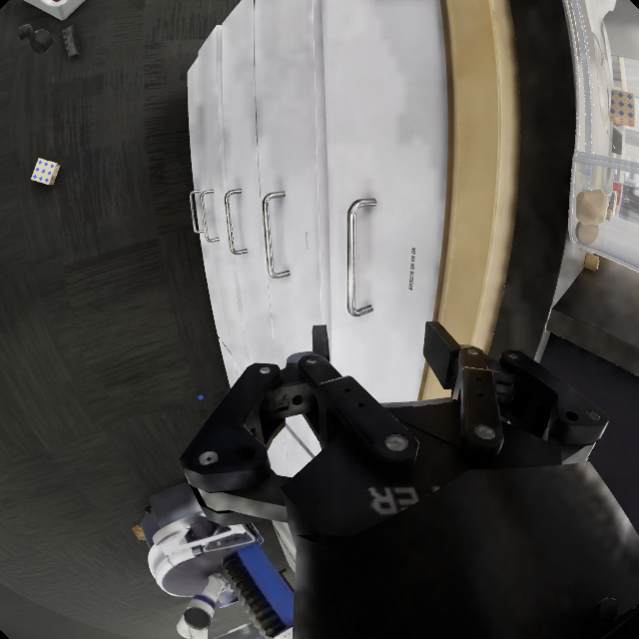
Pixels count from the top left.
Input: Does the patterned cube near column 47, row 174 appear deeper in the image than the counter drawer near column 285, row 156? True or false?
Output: true
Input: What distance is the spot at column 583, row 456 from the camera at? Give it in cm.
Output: 7.2 centimeters
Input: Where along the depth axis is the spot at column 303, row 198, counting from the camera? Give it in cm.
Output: 31.1 centimeters
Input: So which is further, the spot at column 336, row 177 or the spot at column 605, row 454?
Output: the spot at column 336, row 177
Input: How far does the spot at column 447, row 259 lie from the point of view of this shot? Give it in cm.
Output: 19.1 centimeters
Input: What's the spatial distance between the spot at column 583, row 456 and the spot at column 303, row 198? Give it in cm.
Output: 31.8 centimeters
